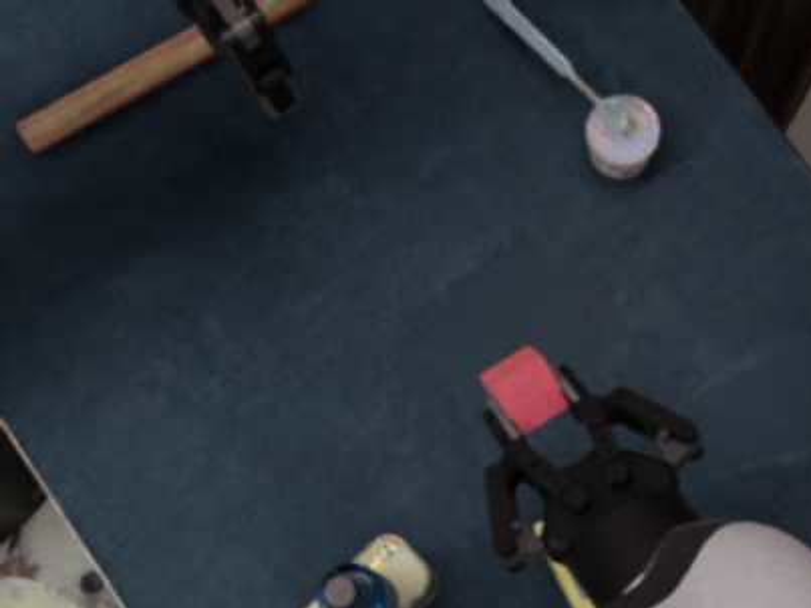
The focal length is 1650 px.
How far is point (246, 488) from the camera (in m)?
1.195
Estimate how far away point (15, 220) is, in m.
1.232
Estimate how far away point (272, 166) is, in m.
1.236
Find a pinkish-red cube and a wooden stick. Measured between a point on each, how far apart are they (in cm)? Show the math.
Pinkish-red cube: at (522, 373), depth ≈ 95.6 cm
Wooden stick: at (161, 63), depth ≈ 122.4 cm
Offset across the image ≈ 35.2 cm
Depth offset = 122.4 − 95.6 = 26.8 cm
Straight-line distance = √(offset across the image² + depth offset²) = √(35.2² + 26.8²) = 44.2 cm
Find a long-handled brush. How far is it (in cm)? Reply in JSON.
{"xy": [502, 7], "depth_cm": 123.7}
